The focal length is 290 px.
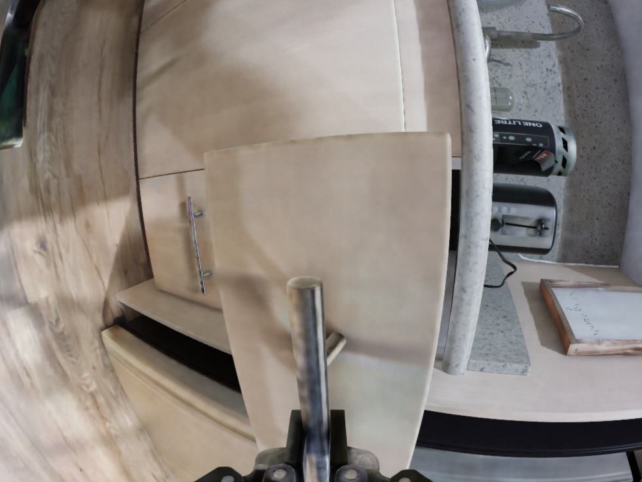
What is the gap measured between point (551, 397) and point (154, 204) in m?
0.86

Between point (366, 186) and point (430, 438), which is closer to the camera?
point (366, 186)

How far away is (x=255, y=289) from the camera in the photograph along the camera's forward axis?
0.459ft

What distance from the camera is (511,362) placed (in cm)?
34.5

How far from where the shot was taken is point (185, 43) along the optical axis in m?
0.48

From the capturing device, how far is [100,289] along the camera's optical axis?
2.107ft

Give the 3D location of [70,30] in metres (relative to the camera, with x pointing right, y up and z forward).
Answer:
(-0.657, 0.548, 0.424)

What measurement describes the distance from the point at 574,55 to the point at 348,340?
109.2cm

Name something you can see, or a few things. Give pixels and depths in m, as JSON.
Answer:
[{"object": "framed whiteboard", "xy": [587, 320], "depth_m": 0.405}]

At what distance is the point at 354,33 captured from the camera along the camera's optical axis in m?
0.34

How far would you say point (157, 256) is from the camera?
678 millimetres

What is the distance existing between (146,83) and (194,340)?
635 mm

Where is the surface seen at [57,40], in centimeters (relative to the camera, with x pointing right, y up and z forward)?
(-67.1, 50.8, 40.3)

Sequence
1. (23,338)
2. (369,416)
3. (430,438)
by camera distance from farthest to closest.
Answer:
(23,338) → (430,438) → (369,416)

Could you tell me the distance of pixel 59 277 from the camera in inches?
20.86

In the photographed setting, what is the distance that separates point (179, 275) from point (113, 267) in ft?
0.80

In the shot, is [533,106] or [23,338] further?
[533,106]

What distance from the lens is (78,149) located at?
1.804ft
